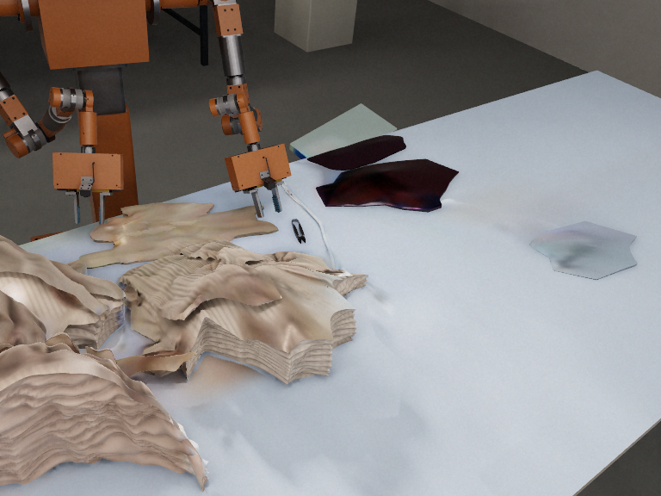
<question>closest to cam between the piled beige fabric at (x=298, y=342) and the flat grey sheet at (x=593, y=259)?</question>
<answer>piled beige fabric</answer>
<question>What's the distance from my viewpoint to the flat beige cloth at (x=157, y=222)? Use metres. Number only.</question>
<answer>1.71</answer>
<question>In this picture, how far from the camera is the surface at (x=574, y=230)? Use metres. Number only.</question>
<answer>1.89</answer>
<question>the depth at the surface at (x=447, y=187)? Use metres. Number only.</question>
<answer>2.01</answer>
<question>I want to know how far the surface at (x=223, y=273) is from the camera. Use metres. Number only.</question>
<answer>1.38</answer>
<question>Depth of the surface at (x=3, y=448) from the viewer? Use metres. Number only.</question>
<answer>1.06</answer>
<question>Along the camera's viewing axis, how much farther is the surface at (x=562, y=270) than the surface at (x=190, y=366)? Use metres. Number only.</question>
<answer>0.40</answer>
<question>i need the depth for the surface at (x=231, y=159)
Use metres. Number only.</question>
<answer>1.66</answer>
